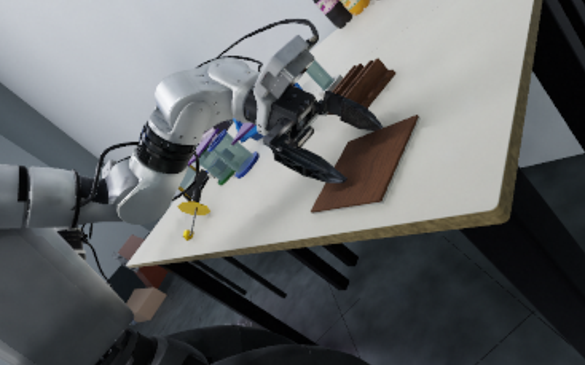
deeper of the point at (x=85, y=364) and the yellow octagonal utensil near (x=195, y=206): The yellow octagonal utensil near (x=195, y=206)
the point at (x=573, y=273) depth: 27.6 cm
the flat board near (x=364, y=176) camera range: 34.0 cm
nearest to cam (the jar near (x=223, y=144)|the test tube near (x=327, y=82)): The test tube
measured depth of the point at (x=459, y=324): 98.8 cm
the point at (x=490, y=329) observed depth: 91.4 cm
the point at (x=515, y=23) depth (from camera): 32.2 cm
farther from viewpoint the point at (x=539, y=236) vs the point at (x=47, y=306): The point at (x=47, y=306)
